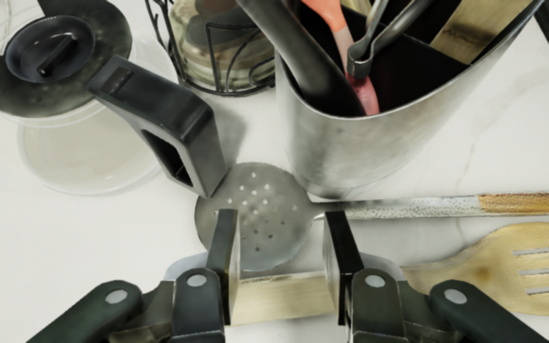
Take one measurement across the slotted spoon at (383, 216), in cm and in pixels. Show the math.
Real size ≈ 24.8 cm
Endpoints: (194, 216), (535, 216)
Apparent size = 535 - 194 = 341 px
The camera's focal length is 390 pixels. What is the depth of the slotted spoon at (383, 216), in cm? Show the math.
Depth = focal length × real size / apparent size = 390 × 24.8 / 341 = 28.4 cm
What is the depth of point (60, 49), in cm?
22.7
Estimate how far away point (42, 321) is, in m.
0.253
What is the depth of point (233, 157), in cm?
30.6
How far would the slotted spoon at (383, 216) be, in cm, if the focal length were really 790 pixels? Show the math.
Depth = focal length × real size / apparent size = 790 × 24.8 / 341 = 57.5 cm
